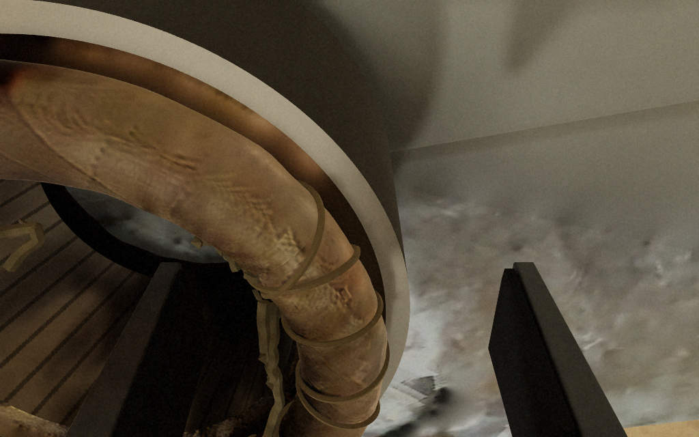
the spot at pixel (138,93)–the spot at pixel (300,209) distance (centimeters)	3.0
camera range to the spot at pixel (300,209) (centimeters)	9.1
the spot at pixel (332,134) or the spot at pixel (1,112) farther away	spot at pixel (332,134)
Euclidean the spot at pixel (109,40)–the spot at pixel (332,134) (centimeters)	4.1
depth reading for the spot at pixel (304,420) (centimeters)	11.9
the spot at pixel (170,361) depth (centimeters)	10.1
